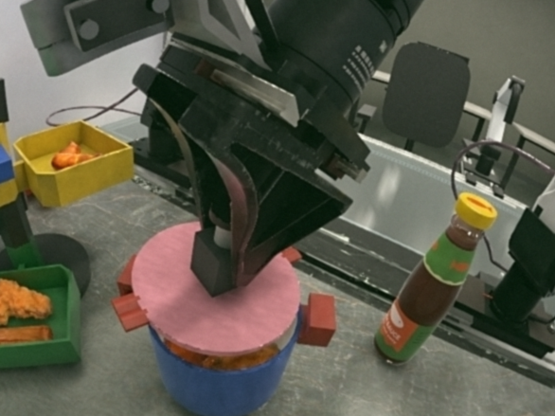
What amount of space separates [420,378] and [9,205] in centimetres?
45.0

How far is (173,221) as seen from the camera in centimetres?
43.9

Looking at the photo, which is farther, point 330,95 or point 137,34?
point 330,95

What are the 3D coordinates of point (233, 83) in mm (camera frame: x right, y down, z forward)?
(-13, -39, 94)

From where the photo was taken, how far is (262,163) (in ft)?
0.381

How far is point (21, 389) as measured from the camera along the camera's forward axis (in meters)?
0.188

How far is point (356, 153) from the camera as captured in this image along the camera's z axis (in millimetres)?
136

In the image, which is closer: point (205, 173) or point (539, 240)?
point (205, 173)

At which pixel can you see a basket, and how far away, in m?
(44, 144), 0.304 m

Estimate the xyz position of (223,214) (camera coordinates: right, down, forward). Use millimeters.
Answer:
(-27, 3, 157)

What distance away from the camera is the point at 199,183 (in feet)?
0.516

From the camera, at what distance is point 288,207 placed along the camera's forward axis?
156mm

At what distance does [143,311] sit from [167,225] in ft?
0.952

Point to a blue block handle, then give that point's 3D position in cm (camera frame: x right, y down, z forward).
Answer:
[5, 168], at (-21.1, -3.3, 18.3)

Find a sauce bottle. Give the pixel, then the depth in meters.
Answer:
(423, 292), 0.241 meters

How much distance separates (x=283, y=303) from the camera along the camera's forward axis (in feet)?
0.612

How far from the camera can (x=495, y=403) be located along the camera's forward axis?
249 millimetres

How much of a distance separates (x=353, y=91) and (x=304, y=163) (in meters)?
0.040

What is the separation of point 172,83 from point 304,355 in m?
0.272

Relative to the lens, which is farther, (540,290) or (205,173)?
(540,290)
